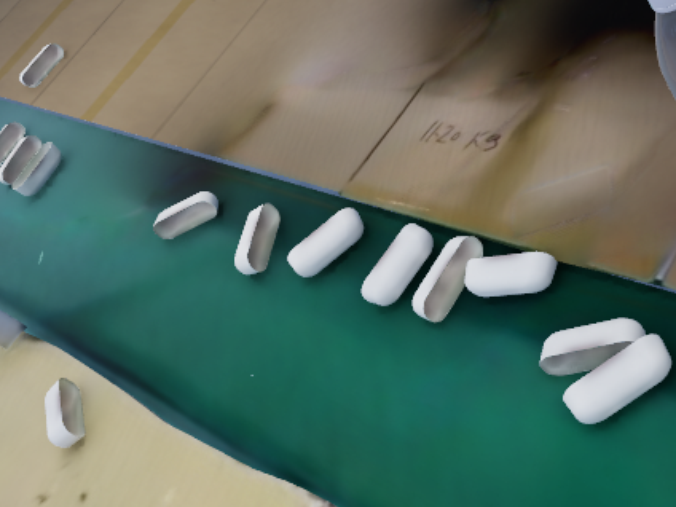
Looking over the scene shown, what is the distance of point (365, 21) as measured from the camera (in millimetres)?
1567

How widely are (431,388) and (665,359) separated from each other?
284 mm

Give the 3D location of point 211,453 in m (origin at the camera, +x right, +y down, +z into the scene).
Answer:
(-0.144, 0.235, 1.185)

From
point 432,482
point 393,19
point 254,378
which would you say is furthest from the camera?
point 393,19

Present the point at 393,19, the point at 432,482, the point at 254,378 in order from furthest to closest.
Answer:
1. the point at 393,19
2. the point at 254,378
3. the point at 432,482

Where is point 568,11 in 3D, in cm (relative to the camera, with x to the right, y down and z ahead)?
(30.5, -32.3, 126.4)

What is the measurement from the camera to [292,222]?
4.591 ft

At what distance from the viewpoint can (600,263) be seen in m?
0.980

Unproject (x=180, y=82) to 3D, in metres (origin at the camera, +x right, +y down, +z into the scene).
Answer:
(-0.272, -0.306, 1.830)

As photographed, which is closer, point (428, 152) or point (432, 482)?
point (432, 482)

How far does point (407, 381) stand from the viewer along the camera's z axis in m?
1.084

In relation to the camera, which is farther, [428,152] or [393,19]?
[393,19]

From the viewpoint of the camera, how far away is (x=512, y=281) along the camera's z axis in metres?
1.030

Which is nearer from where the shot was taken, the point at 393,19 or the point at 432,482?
the point at 432,482

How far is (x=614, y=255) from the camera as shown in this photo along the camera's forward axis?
0.974 metres

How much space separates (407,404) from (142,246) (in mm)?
682

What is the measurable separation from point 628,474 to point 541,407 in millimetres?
129

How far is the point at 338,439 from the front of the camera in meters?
1.098

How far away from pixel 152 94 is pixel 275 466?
941 mm

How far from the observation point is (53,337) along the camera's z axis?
1.605m

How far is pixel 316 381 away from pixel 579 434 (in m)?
0.373

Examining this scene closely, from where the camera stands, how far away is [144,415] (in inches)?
51.53

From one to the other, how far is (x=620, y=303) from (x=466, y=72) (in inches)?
19.06
